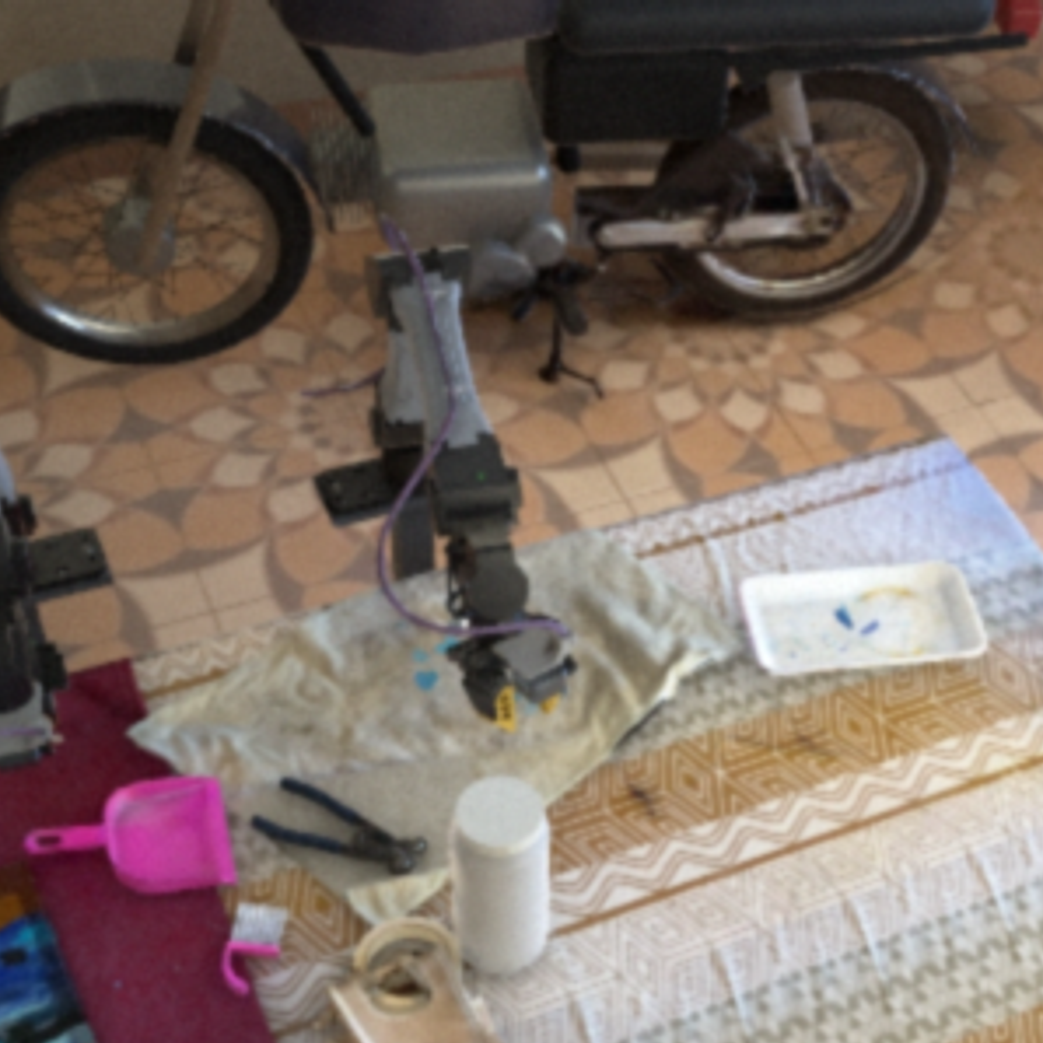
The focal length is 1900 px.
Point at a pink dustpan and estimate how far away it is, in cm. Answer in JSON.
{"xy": [173, 838], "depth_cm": 189.7}
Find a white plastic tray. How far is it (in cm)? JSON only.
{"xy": [792, 638], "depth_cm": 216.6}
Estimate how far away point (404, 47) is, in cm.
294.5
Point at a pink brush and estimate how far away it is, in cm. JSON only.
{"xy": [246, 932], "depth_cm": 183.7}
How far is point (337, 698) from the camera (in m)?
2.04
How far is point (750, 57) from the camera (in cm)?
317.1
